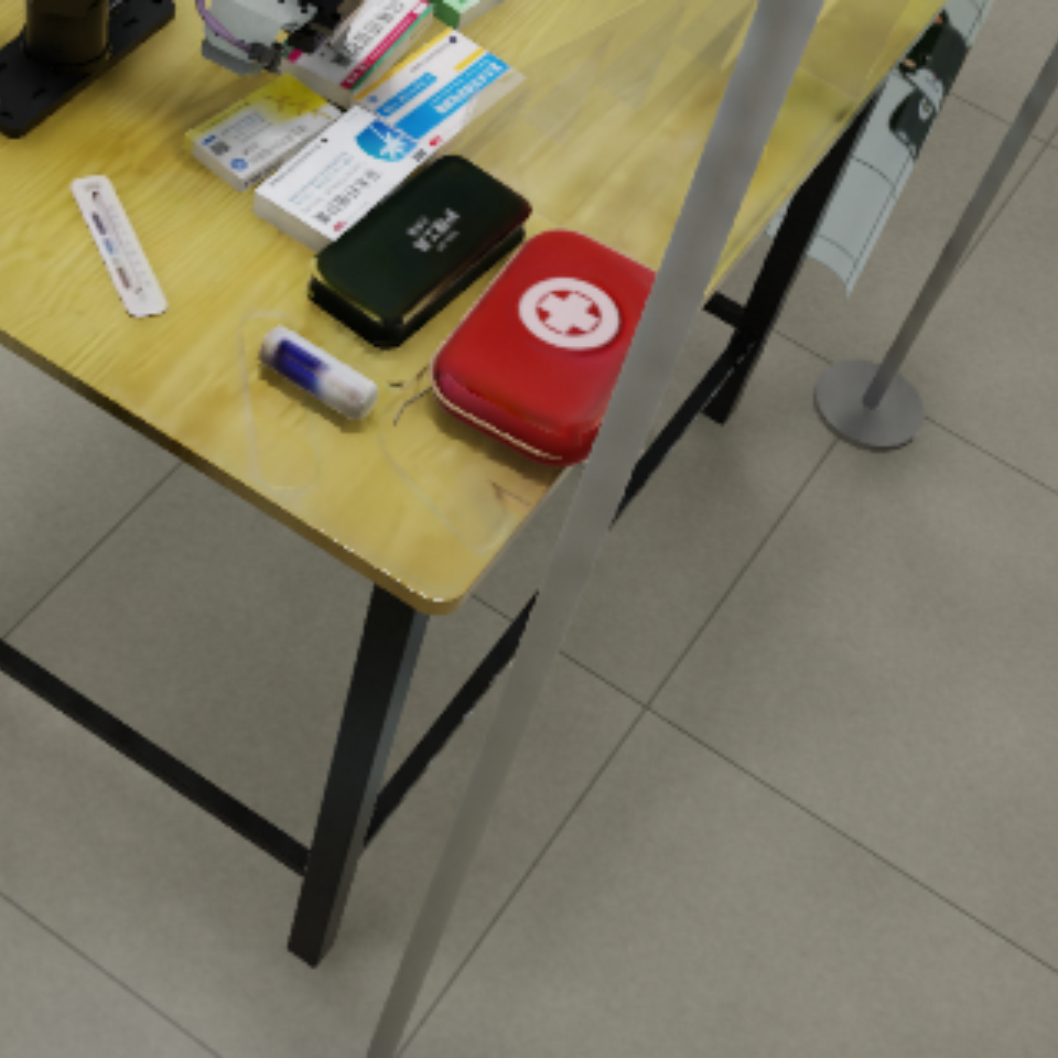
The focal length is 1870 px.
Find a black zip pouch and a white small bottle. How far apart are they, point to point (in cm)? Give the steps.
Black zip pouch: at (444, 236), depth ≈ 136.3 cm
White small bottle: at (345, 391), depth ≈ 127.2 cm
Difference in the image plane ≈ 14.0 cm
Depth difference = 136.3 − 127.2 = 9.1 cm
Distance = √(difference in the image plane² + depth difference²) = √(14.0² + 9.1²) = 16.7 cm
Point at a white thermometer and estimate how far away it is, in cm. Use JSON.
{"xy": [127, 269], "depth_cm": 133.9}
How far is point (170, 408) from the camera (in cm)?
127.9
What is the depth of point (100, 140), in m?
1.419
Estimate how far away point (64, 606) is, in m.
2.044
